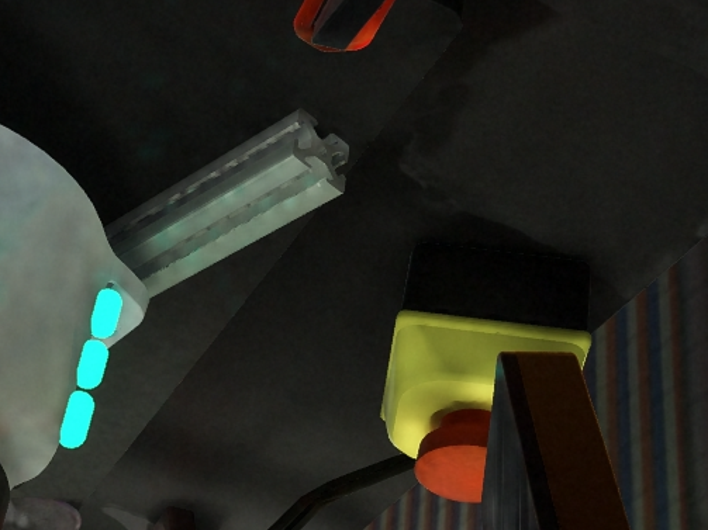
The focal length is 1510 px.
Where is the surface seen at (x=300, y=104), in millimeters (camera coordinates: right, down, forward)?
(-20, -60, 561)

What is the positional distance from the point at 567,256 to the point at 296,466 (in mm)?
229

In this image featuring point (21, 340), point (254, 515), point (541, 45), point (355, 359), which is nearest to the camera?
point (21, 340)

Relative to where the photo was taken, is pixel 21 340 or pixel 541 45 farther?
pixel 541 45

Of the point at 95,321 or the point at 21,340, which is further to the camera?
the point at 95,321

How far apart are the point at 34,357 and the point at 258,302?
183 millimetres

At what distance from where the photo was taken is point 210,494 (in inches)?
32.82

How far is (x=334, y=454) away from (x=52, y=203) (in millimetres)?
302

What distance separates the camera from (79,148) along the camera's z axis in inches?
23.28

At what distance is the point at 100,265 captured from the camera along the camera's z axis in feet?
1.83

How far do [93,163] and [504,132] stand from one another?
0.16m

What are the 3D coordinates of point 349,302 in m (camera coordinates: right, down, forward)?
(-0.002, 0.017, 0.679)

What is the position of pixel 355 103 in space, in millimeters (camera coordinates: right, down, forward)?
(0, -60, 558)

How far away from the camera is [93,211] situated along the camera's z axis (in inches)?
21.58

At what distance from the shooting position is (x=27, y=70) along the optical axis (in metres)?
0.56

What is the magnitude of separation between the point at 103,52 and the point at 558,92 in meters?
0.17

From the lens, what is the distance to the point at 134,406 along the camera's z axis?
2.438 feet

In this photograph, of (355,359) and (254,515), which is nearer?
(355,359)

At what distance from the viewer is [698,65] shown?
1.792 feet

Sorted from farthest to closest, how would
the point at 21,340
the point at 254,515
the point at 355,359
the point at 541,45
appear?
1. the point at 254,515
2. the point at 355,359
3. the point at 541,45
4. the point at 21,340

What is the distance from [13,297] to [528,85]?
20.3cm

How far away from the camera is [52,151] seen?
59.4cm

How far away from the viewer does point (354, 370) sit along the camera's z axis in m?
0.72
